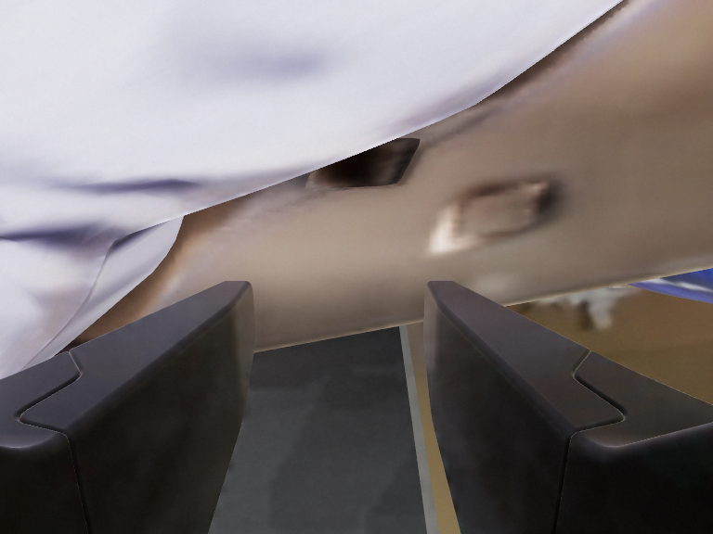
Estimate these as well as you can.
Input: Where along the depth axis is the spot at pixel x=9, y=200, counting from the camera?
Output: 9.9 centimetres
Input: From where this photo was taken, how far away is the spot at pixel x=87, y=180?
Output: 9.9 centimetres
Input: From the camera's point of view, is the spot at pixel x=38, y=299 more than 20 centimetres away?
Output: no
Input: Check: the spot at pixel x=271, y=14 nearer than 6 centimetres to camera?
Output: no
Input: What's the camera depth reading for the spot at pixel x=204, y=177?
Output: 10.5 centimetres
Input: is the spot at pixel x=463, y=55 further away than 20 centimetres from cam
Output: no
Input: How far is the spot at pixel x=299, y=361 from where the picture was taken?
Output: 36.5 centimetres
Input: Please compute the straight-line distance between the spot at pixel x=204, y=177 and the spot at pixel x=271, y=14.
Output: 2.8 centimetres
